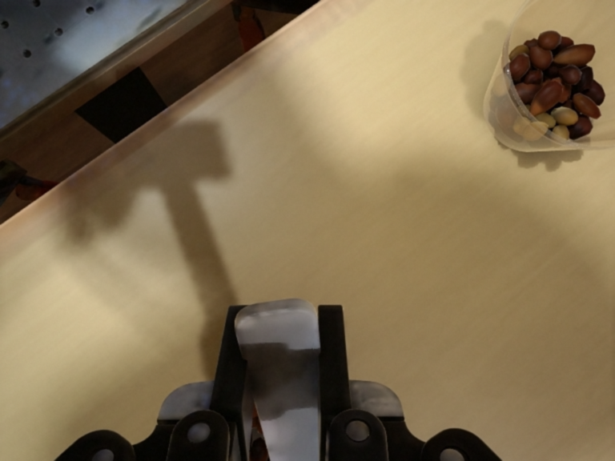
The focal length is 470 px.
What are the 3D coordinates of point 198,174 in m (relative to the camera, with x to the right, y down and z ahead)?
(-0.065, -0.034, 0.283)

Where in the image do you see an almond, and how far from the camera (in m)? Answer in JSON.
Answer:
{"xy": [588, 51], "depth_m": 0.259}

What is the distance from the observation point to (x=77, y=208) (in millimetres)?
278

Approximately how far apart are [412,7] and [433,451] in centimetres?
27.9

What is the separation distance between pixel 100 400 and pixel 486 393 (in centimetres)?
22.1

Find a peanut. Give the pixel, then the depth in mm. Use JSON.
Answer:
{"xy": [560, 113], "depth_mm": 263}

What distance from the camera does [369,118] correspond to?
0.290 m

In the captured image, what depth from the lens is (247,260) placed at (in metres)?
0.279

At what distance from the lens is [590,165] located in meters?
0.293

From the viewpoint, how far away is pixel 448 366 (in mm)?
277

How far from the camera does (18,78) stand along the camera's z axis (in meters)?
0.308

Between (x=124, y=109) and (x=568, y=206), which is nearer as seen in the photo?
(x=568, y=206)

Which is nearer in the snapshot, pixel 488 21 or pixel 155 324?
pixel 155 324

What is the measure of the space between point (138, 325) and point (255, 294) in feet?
0.226

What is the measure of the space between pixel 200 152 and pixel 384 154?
111mm

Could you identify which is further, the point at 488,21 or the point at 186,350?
the point at 488,21

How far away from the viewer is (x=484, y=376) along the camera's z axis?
27.8 centimetres

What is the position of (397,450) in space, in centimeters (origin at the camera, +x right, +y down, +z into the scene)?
(1.9, 4.6, 9.9)

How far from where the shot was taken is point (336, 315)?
0.131 m
